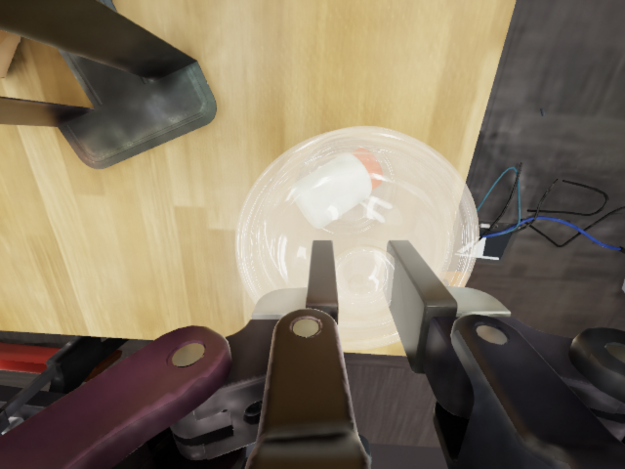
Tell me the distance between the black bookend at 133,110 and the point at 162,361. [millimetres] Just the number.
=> 214
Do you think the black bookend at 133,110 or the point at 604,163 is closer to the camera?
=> black bookend at 133,110
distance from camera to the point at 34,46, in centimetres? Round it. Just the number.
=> 18
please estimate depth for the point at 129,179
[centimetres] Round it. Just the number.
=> 21
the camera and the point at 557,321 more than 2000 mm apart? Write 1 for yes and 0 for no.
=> 0
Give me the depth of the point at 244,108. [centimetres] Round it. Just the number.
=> 19
